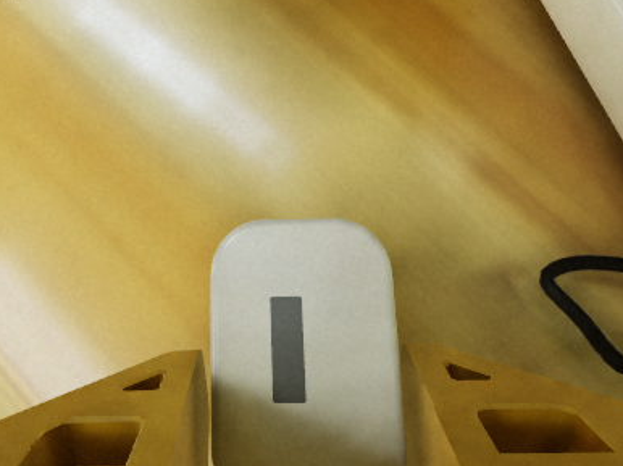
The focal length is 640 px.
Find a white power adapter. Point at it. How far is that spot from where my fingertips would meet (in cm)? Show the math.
Where the fingertips would meet: pixel (302, 367), depth ≈ 9.4 cm
White power adapter: pixel (281, 305), depth ≈ 8.5 cm
Forward = object depth − fingertip depth = 8.5 − 9.4 = -0.9 cm
Right of the fingertips ≈ -0.3 cm
Down from the fingertips ≈ -1.1 cm
Straight-line distance = √(forward² + right² + down²) = √((-0.9)² + (-0.3)² + (-1.1)²) = 1.5 cm
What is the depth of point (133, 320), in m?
0.15
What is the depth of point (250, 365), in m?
0.08
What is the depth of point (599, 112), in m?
0.14
